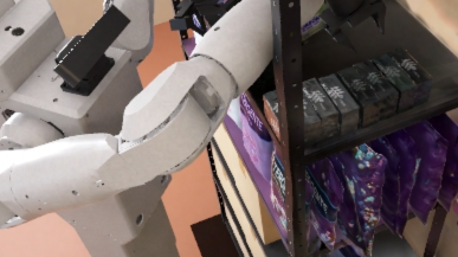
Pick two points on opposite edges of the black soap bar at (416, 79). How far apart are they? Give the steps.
Real size ~ 11.6 cm
Edge pixels: (400, 47), (427, 101)
Apparent size = sqrt((427 - 400)**2 + (101 - 47)**2) = 60 px
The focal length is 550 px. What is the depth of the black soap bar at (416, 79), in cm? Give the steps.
Depth = focal length * real size / apparent size = 550 * 11.6 / 60 = 106.3 cm
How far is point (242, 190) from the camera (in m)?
1.81
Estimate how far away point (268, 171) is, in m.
1.37
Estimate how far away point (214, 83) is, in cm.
78.3
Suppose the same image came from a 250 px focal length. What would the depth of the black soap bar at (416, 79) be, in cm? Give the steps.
Depth = focal length * real size / apparent size = 250 * 11.6 / 60 = 48.3 cm
